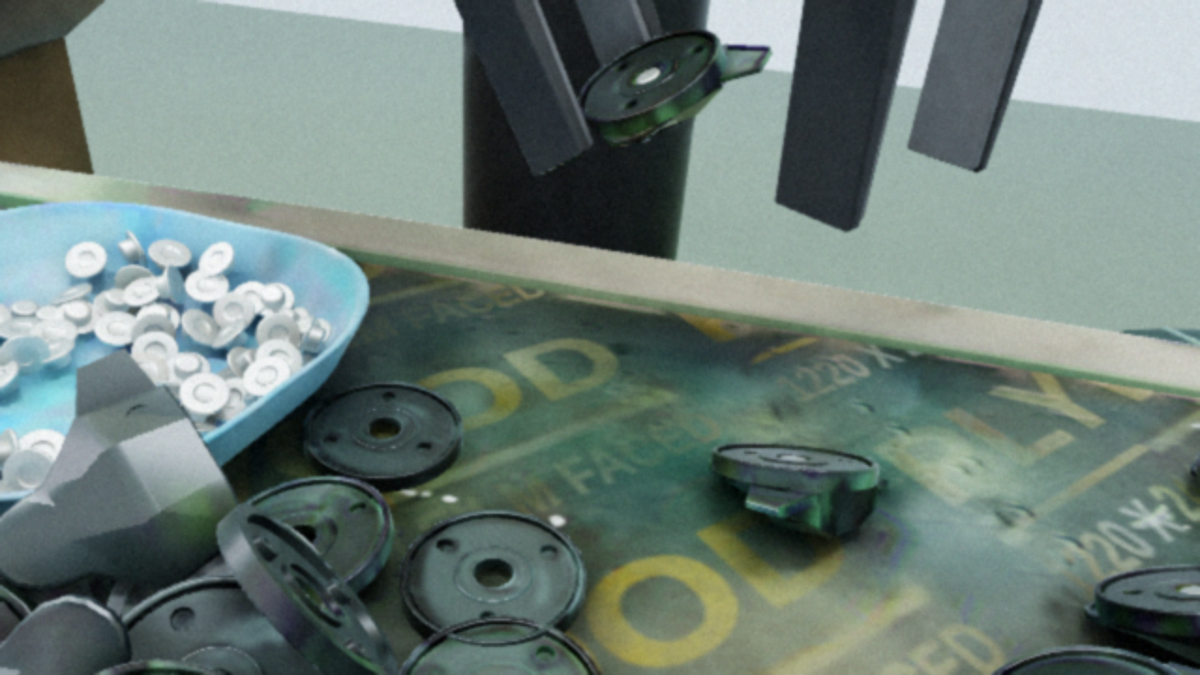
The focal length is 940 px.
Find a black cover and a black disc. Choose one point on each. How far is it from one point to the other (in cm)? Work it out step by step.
Black cover: at (359, 411), depth ≈ 27.1 cm
Black disc: at (482, 542), depth ≈ 23.2 cm
Difference in the image plane ≈ 5.0 cm
Depth difference = 27.1 - 23.2 = 3.9 cm
Total distance = sqrt(difference in the image plane^2 + depth difference^2) = sqrt(5.0^2 + 3.9^2) = 6.3 cm
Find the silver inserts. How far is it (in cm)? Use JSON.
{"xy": [229, 383], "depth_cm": 26.6}
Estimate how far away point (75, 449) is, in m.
0.188
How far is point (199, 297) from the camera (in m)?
0.297
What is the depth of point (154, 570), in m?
0.183
